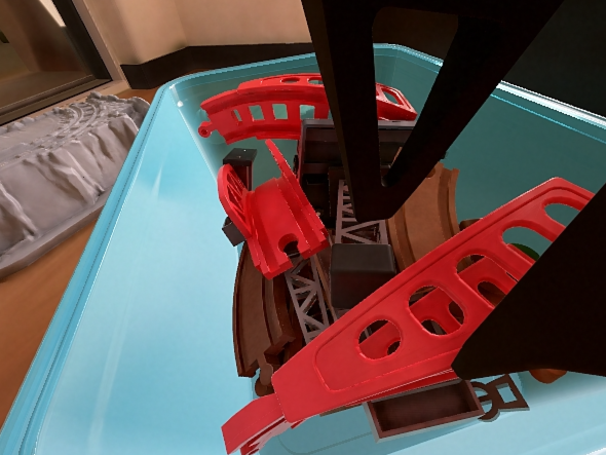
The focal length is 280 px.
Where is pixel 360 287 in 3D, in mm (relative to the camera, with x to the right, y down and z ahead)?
(29, 30, 139)

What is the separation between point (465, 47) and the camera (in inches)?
2.98

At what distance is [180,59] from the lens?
0.79m

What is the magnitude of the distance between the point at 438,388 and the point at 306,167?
0.506ft

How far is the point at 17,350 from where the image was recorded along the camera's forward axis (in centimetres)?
22.1

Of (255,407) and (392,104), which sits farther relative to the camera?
(392,104)

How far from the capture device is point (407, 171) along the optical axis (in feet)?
0.29

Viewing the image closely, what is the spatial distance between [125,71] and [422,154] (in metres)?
0.90

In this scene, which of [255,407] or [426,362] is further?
[255,407]

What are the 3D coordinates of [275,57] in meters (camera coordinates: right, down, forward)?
(-0.072, -0.457, 0.736)

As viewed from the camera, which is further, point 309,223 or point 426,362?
point 309,223

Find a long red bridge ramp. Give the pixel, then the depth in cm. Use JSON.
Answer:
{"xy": [222, 102], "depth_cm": 23.1}

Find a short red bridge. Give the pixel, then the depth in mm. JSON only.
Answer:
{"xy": [268, 206], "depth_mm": 189}

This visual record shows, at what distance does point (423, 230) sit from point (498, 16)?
0.11m

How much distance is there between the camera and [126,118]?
365 mm

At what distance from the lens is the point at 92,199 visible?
0.34 metres

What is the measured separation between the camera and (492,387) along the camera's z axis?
15.3 centimetres

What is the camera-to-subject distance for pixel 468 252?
0.10 meters

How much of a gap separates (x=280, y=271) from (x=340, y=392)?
0.08 m
